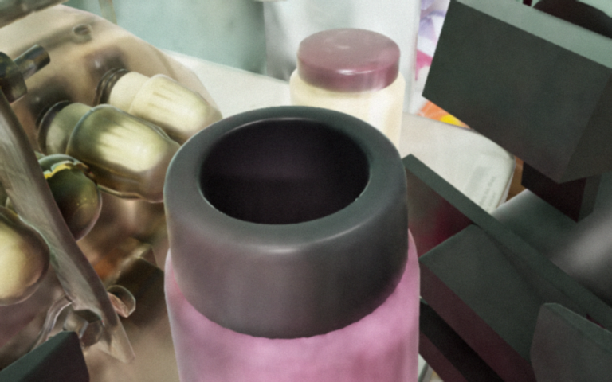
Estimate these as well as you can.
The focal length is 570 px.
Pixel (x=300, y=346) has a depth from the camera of 9.7 centimeters.
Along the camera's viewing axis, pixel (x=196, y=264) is 9.4 centimeters out.
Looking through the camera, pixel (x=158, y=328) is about 24.6 centimeters away.
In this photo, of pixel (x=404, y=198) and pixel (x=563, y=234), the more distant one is pixel (x=563, y=234).
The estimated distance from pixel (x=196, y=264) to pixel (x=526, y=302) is 10.1 centimeters.
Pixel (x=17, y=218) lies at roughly 16.7 centimeters from the camera.
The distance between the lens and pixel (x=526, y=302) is 15.5 centimeters.
